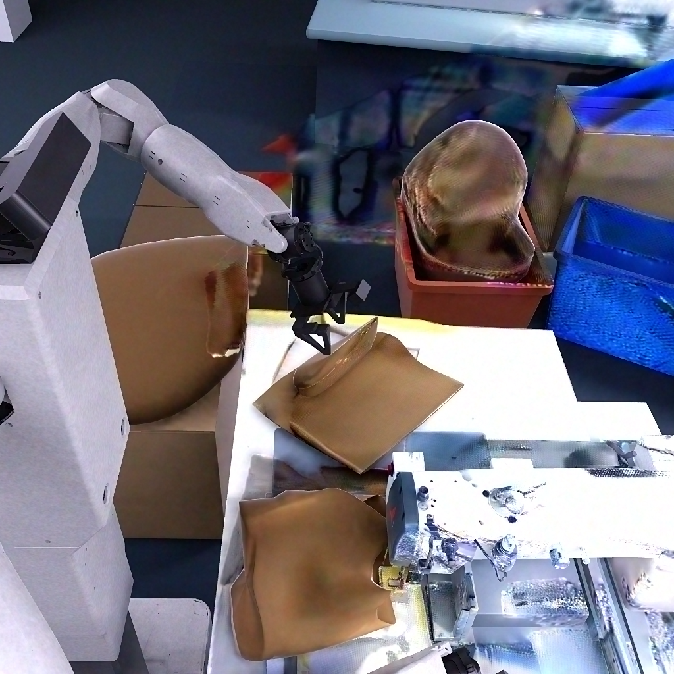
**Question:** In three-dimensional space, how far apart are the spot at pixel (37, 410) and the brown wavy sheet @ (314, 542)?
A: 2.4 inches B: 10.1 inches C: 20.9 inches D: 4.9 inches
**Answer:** C

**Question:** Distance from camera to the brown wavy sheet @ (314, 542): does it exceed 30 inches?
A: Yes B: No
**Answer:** A

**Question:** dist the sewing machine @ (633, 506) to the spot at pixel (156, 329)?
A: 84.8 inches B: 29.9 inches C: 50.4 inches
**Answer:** C

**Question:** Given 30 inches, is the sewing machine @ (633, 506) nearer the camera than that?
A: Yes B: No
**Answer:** B

